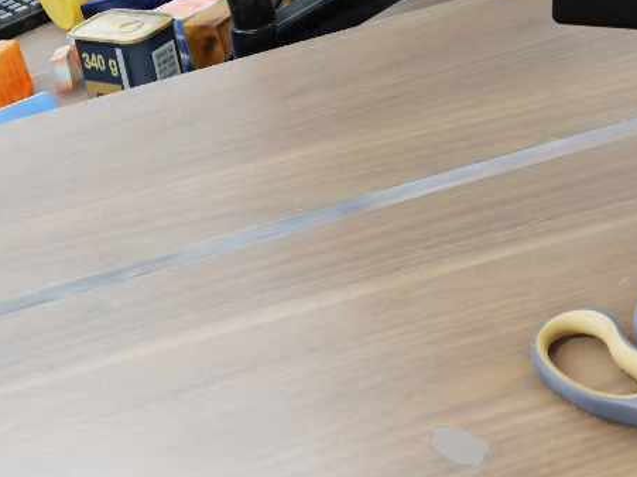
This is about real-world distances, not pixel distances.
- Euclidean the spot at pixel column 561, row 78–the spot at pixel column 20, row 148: 37.1 centimetres
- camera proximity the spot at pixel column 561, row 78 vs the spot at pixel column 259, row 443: the spot at pixel column 259, row 443
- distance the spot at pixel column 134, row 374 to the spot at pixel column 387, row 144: 22.6 centimetres
